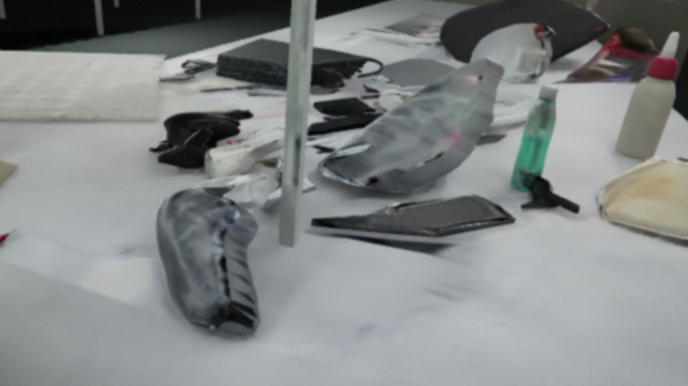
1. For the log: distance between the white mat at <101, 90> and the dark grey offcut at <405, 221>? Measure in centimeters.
100.2cm
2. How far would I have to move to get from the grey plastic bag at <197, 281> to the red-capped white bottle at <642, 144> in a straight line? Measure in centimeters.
115.3cm
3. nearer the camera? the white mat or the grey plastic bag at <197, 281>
the grey plastic bag
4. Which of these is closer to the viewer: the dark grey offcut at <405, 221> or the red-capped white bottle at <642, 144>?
the dark grey offcut
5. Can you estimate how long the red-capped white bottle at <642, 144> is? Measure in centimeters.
31.2cm
